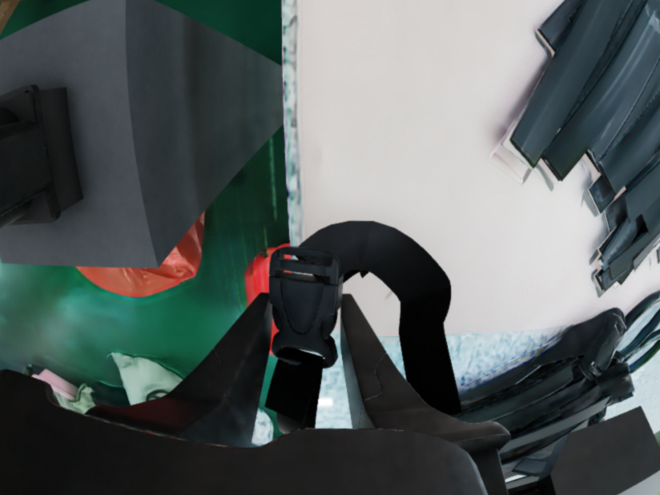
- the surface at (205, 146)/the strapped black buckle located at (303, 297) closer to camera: strapped black buckle located at (303, 297)
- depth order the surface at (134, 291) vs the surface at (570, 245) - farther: surface at (134, 291)
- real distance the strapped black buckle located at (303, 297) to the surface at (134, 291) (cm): 97.0
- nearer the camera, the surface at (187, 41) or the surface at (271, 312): surface at (271, 312)
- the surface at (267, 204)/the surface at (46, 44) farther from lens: surface at (267, 204)
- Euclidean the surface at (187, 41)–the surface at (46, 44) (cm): 9.6
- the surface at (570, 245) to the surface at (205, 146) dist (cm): 25.5
